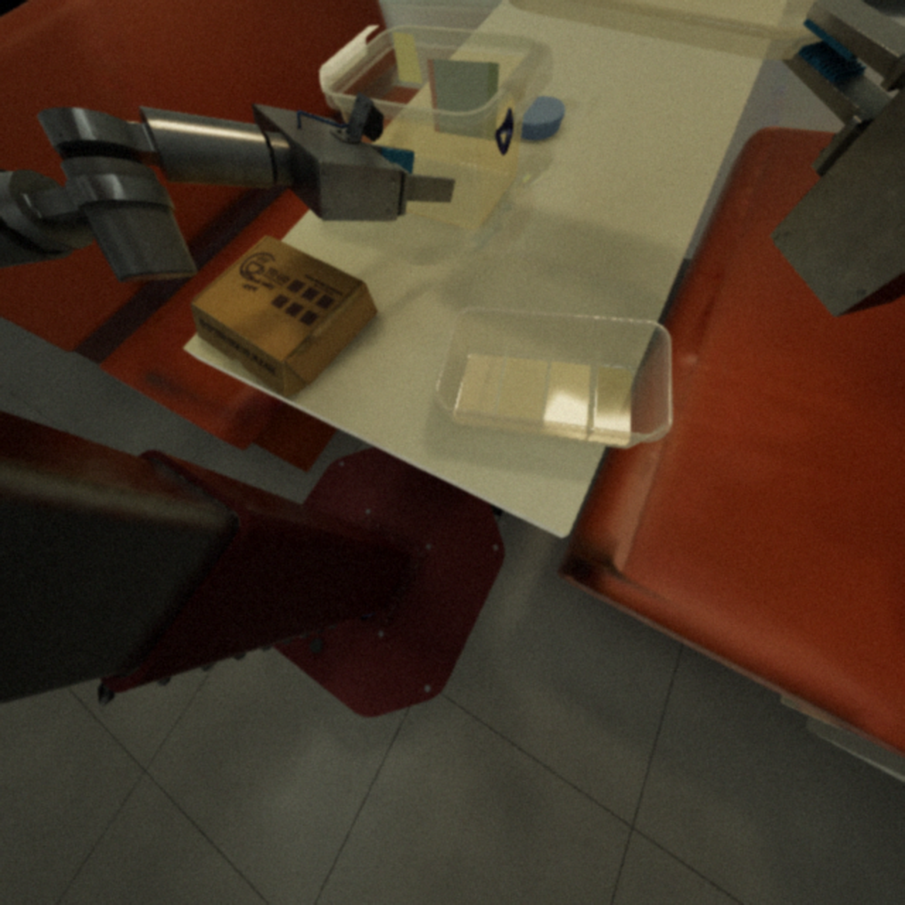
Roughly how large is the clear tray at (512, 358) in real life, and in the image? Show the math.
Actual size ≈ 23.3 cm
Edge pixels: (439, 368), (671, 386)
Apparent size = √((671 − 439)² + (386 − 368)²) = 233 px
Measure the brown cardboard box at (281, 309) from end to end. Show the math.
Actual size ≈ 17.9 cm
Edge pixels: (234, 360), (325, 263)
Apparent size = √((325 − 234)² + (360 − 263)²) = 133 px
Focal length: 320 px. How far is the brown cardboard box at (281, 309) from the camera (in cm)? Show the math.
Depth = focal length × actual size ÷ apparent size = 320 × 17.9 ÷ 133 = 43.1 cm
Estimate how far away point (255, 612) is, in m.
0.293
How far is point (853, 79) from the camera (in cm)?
20.2
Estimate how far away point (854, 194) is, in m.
0.198
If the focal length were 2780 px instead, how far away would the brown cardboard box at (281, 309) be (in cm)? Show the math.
Depth = focal length × actual size ÷ apparent size = 2780 × 17.9 ÷ 133 = 374.2 cm
